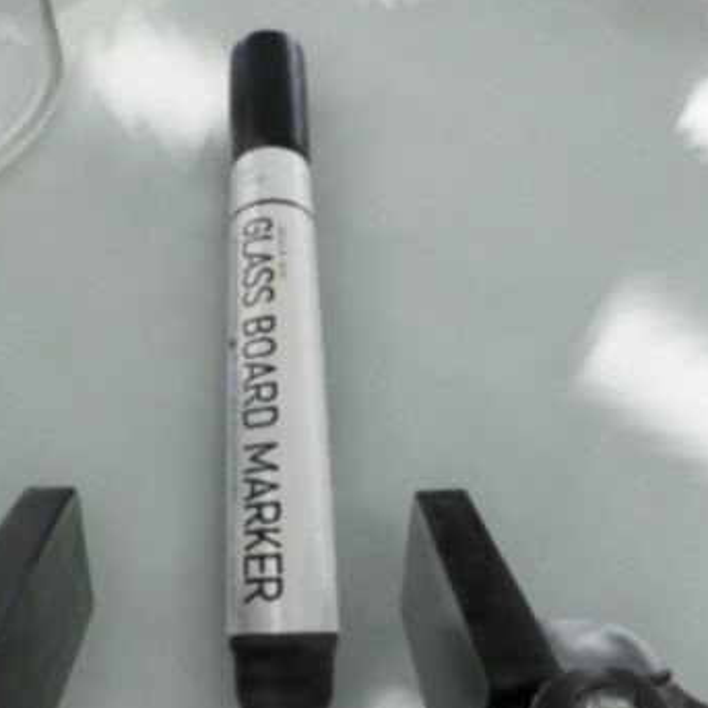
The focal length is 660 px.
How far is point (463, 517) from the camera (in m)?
0.073
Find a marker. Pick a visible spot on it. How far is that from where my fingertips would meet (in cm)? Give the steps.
Where the fingertips would meet: at (245, 544), depth ≈ 8.5 cm
Marker: at (285, 597), depth ≈ 7.9 cm
Ahead = object depth - fingertip depth = 7.9 - 8.5 = -0.6 cm
Right of the fingertips ≈ 0.6 cm
Down from the fingertips ≈ 0.5 cm
Distance = √(ahead² + right² + down²) = √((-0.6)² + 0.6² + 0.5²) = 1.0 cm
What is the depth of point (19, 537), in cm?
6.7
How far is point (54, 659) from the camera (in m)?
0.065
